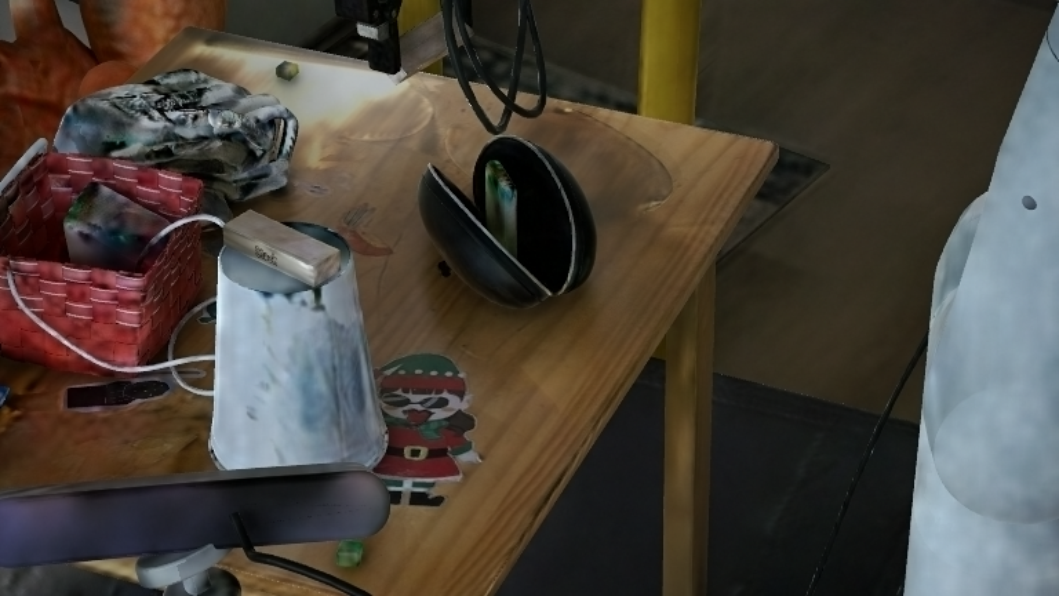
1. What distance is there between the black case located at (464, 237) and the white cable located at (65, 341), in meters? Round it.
0.3 m
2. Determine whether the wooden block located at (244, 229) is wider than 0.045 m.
no
